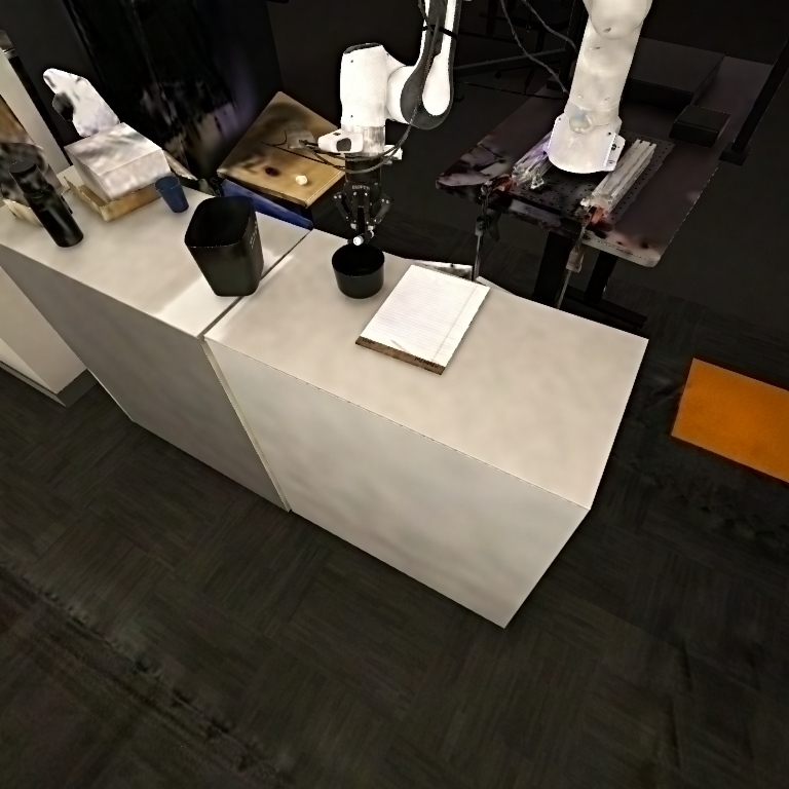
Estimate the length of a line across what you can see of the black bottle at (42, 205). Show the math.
True size ≈ 7.5 cm
Edge pixels: (33, 211), (58, 195)
Size in pixels = √((58 − 33)² + (211 − 195)²) = 30 px
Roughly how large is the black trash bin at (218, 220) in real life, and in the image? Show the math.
True size ≈ 24.3 cm
Edge pixels: (215, 197), (231, 296)
Size in pixels = √((231 − 215)² + (296 − 197)²) = 100 px
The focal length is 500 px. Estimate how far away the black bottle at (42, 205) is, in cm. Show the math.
Depth = focal length × true size ÷ size in pixels = 500 × 7.5 ÷ 30 = 125.0 cm
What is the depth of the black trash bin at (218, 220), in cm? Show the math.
Depth = focal length × true size ÷ size in pixels = 500 × 24.3 ÷ 100 = 121.5 cm
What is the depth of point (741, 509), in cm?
196.6
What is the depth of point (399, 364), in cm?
110.3
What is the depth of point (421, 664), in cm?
168.7
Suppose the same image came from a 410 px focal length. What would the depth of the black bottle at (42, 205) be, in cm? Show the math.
Depth = focal length × true size ÷ size in pixels = 410 × 7.5 ÷ 30 = 102.5 cm
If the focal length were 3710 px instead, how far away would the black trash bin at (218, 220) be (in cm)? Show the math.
Depth = focal length × true size ÷ size in pixels = 3710 × 24.3 ÷ 100 = 901.5 cm
